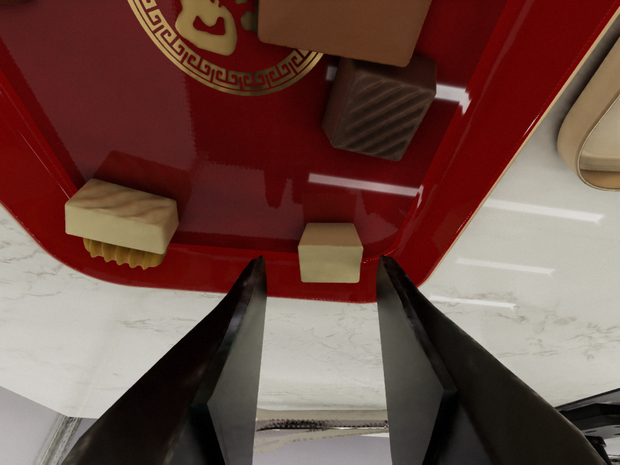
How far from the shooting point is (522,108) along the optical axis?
79mm

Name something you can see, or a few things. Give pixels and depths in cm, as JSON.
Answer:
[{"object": "white oblong chocolate", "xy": [129, 206], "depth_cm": 11.4}, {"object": "dark square chocolate", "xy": [394, 103], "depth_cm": 7.7}, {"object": "white square chocolate", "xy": [328, 250], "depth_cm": 12.3}]

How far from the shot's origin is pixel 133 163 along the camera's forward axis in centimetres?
11.3

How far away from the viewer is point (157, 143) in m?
0.11

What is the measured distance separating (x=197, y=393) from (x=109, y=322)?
0.691 feet

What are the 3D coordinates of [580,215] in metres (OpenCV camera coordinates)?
(0.120, -0.008, 0.131)

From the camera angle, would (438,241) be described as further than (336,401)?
No

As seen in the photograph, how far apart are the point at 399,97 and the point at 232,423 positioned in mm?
98

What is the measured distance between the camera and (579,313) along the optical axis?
0.20 m

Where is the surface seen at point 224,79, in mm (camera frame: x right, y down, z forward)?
(-26, -46, 89)

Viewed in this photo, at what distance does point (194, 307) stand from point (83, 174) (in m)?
0.12

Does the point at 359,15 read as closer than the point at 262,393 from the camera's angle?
Yes

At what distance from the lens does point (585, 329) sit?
0.21 m

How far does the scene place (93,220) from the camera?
0.361 feet

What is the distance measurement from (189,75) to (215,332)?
0.08 meters

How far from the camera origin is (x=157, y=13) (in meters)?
0.08

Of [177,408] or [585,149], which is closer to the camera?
[177,408]

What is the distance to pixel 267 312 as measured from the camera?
0.685 ft
